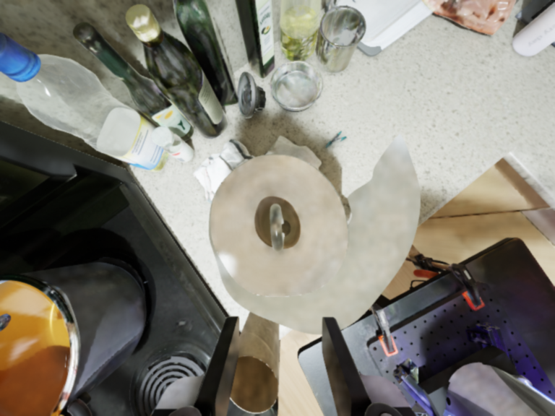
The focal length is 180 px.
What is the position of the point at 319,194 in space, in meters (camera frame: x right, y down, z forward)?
(0.037, -0.012, 0.161)

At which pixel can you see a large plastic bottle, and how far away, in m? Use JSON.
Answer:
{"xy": [112, 131], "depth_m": 0.331}

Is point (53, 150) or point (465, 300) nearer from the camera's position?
point (53, 150)

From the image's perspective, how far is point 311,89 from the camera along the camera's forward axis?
1.578 feet

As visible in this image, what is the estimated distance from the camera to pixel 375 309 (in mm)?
389

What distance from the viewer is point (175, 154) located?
0.411 meters

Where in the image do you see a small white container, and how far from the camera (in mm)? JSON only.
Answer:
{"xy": [182, 150], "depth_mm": 415}

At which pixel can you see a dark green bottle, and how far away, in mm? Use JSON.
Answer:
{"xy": [194, 88], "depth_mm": 321}

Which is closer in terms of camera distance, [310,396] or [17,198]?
[17,198]

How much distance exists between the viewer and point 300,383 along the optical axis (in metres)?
1.183

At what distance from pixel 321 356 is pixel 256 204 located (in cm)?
43.9

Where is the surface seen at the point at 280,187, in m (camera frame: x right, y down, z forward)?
(0.002, -0.018, 0.162)

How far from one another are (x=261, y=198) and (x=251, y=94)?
1.135ft

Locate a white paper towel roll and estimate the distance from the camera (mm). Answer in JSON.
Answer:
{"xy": [336, 282], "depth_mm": 242}

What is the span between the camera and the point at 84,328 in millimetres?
260

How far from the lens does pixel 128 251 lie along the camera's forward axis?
1.336 ft

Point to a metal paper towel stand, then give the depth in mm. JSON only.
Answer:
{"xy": [274, 213], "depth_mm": 137}

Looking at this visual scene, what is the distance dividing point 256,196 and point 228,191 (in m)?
0.026

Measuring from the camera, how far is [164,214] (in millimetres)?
460

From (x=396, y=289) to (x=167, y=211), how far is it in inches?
56.41

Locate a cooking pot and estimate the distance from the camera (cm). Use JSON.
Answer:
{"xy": [121, 323], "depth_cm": 31.4}

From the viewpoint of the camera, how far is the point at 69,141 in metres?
0.385

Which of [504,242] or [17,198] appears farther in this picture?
[504,242]
